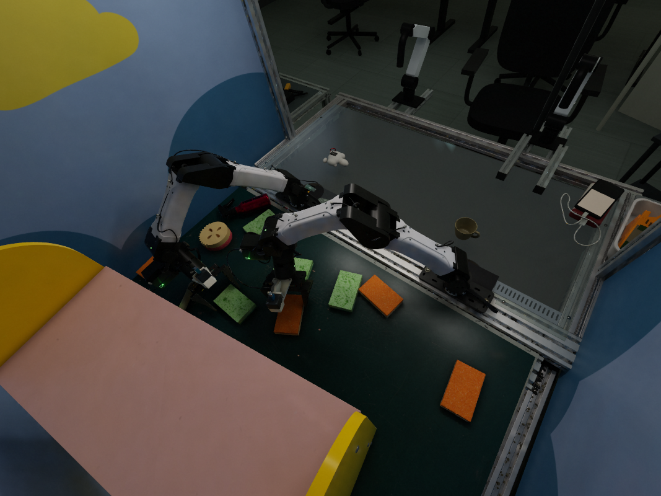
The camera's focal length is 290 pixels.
(1) distance camera the spot at (181, 214)
Answer in cm. A rough figure will do. Leave out the unit.
Solution: 78
(2) distance camera the orange cleaning sponge at (384, 294)
Answer in cm. A rough figure will do. Leave out the unit.
Solution: 82
(3) distance camera the green cleaning sponge at (235, 298)
Answer in cm. A rough figure will do. Leave out the unit.
Solution: 89
